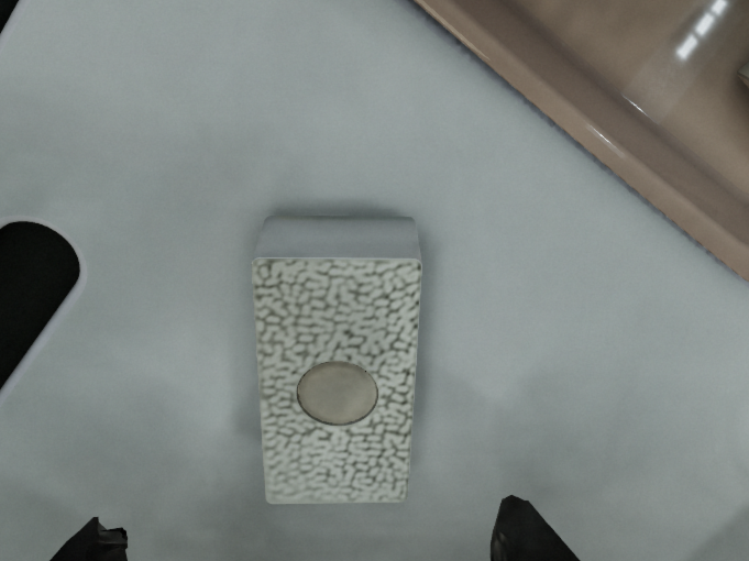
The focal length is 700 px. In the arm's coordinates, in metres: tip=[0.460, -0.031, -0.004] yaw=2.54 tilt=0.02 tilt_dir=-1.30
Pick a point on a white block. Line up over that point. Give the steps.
White block: at (343, 271)
Where the gripper would land: (324, 377)
Gap right in the picture ≈ 0.005 m
Gap up in the picture ≈ 0.029 m
Picture right, in the arm's axes = (cos(yaw), sin(yaw)) = (cos(2.54), sin(2.54)) = (-0.824, 0.566)
Picture up, in the arm's axes = (-sin(yaw), cos(yaw)) = (-0.566, -0.824)
Move = gap right × picture right + gap up × picture up = 0.005 × (-0.824, 0.566) + 0.029 × (-0.566, -0.824) = (-0.021, -0.021) m
New position = tip + move = (0.460, -0.031) + (-0.021, -0.021) = (0.439, -0.052) m
Distance to move = √((-0.021)² + (-0.021)²) = 0.030 m
Already lined up (within 0.02 m)? 0.030 ≥ 0.02, so no
